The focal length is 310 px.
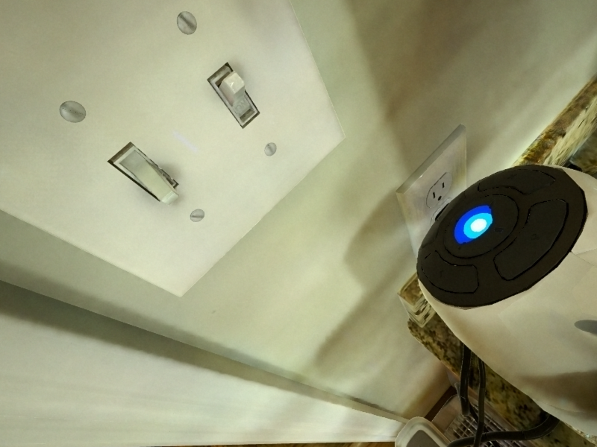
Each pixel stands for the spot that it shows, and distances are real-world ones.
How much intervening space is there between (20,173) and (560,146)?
515 millimetres

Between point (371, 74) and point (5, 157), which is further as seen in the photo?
point (371, 74)

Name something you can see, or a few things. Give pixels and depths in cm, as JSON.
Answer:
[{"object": "wall outlet", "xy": [439, 170], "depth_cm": 25.6}, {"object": "black power cord", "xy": [481, 365], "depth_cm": 33.6}, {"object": "light switch toggle", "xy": [239, 103], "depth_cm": 12.5}]

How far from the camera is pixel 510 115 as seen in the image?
0.30 metres

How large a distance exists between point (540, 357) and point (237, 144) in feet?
0.46

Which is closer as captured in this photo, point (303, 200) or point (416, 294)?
point (303, 200)

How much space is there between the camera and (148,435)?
19.5cm

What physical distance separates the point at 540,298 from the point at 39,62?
16.3cm

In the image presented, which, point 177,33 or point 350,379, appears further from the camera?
point 350,379

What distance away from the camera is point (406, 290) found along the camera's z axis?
353mm

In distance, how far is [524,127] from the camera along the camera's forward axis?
0.34 metres

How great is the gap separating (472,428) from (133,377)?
2.979 feet

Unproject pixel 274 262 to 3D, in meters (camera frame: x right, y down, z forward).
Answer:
(-0.015, 0.024, 0.201)

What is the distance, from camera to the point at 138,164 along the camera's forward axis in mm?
115

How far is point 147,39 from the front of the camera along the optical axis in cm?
9.6

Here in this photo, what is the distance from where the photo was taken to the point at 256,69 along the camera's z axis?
12.2cm

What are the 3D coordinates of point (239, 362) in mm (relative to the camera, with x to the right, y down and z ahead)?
(-43, 102, 235)

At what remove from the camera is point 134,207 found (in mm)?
122
